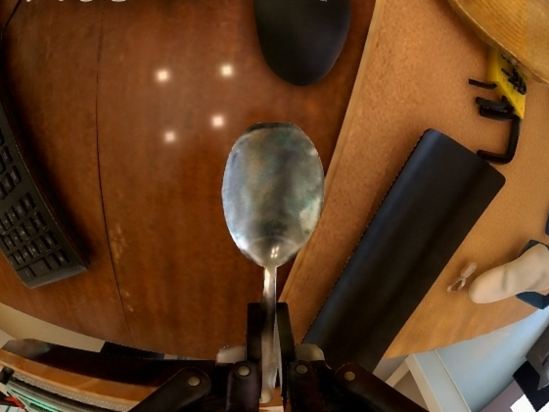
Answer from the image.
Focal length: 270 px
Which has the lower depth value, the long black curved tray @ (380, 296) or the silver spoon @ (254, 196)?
the silver spoon

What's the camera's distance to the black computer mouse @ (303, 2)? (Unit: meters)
approx. 0.12 meters

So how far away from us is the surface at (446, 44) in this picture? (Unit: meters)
approx. 0.15 meters

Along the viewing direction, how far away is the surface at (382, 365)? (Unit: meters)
approx. 1.56 meters

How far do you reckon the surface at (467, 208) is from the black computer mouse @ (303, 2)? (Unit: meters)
approx. 0.20 meters

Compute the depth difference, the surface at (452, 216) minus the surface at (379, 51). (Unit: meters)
approx. 0.04 meters

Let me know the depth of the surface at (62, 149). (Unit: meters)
approx. 0.17 meters

